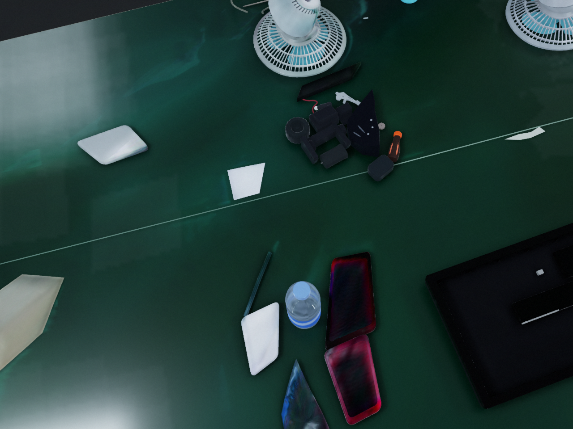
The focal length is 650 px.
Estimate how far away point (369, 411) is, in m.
1.269
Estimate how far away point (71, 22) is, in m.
2.629
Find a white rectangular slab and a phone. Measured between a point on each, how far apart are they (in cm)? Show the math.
White rectangular slab: pixel (260, 323), depth ≈ 134.8 cm
Phone: pixel (344, 296), depth ≈ 136.3 cm
Difference in the image plane ≈ 18.3 cm
Depth difference = 136.3 - 134.8 = 1.5 cm
Distance = √(difference in the image plane² + depth difference²) = √(18.3² + 1.5²) = 18.4 cm
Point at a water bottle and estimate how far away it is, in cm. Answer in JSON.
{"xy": [308, 314], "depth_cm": 123.5}
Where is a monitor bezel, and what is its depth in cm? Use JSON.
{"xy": [543, 237], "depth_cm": 135.5}
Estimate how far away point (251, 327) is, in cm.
134.6
